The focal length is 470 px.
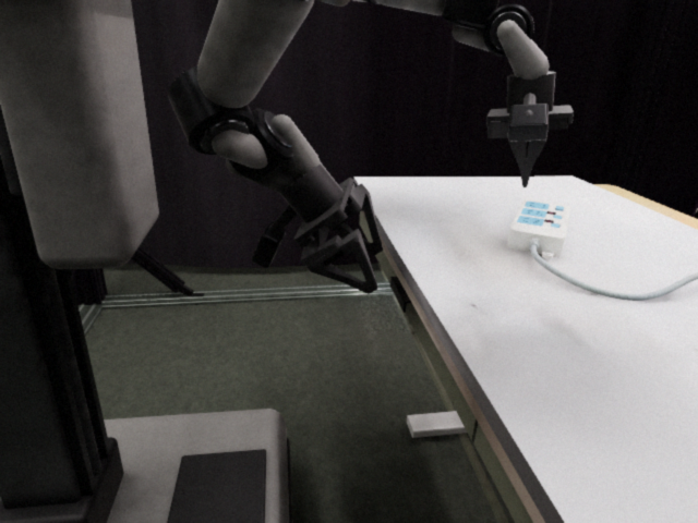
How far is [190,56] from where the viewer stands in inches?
64.84

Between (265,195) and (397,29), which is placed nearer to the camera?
(397,29)

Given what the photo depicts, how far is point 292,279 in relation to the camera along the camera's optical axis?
1.96 meters

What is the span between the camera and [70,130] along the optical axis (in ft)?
1.44

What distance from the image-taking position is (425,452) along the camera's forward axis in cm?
114.0

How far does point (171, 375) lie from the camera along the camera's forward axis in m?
1.37

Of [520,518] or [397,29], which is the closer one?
[520,518]

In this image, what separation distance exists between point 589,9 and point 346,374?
1652 mm

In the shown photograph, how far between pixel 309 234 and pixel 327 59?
4.480ft

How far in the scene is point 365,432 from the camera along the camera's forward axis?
3.918 ft

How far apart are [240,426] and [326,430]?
0.32 meters

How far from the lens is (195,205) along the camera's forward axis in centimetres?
184.2

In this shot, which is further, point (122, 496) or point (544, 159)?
point (544, 159)

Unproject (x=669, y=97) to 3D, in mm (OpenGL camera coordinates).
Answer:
(1268, 650, -1877)

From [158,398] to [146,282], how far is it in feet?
2.39

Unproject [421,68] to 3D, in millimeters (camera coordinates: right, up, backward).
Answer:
(269, 717, -1755)

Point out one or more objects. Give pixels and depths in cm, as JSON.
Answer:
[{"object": "grey power cord", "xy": [543, 264], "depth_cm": 56.6}, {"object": "white power strip", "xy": [532, 222], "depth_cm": 65.8}]

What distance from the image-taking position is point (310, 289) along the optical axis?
1.84 metres
